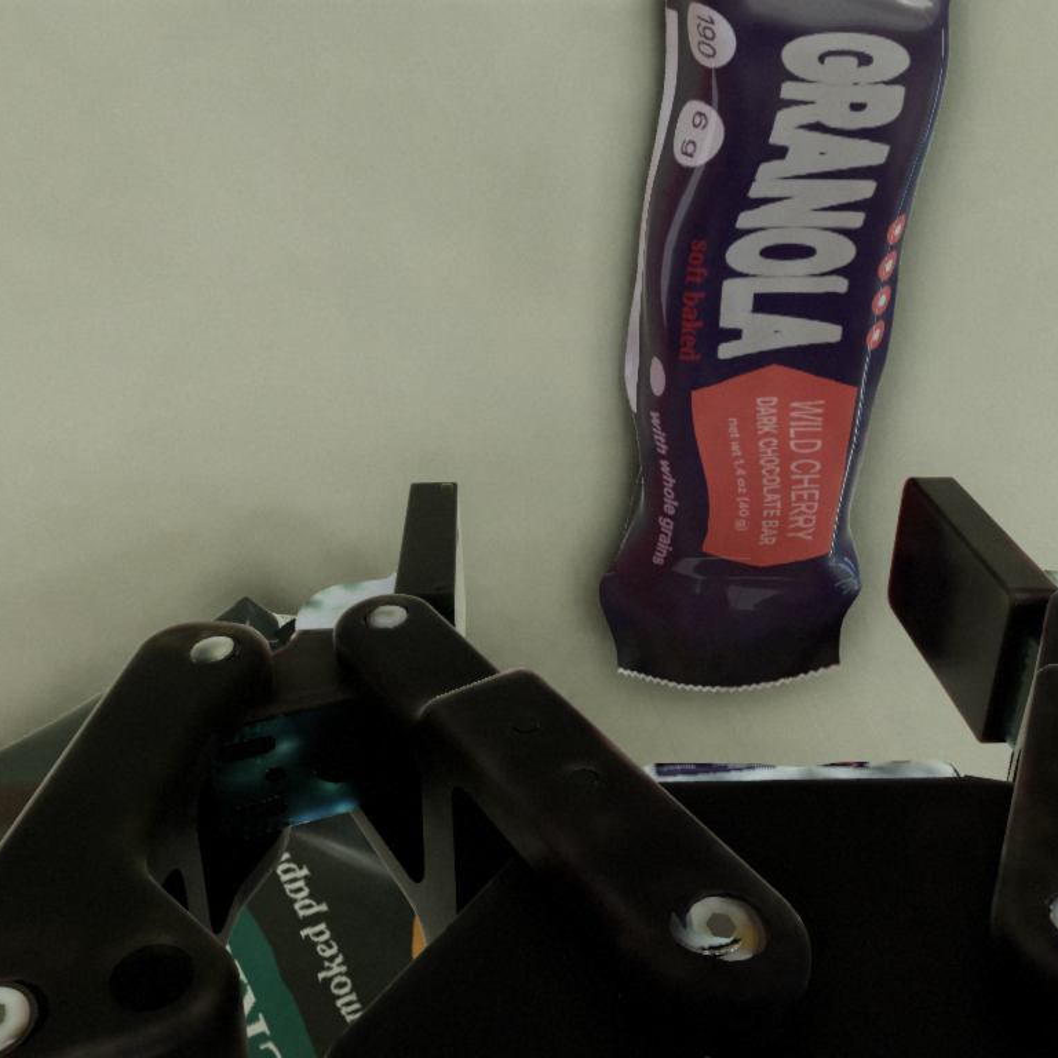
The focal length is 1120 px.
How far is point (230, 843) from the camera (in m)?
0.122
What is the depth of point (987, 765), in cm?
25.4
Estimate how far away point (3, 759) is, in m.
0.229
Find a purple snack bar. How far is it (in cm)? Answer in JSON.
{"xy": [841, 146], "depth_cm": 18.3}
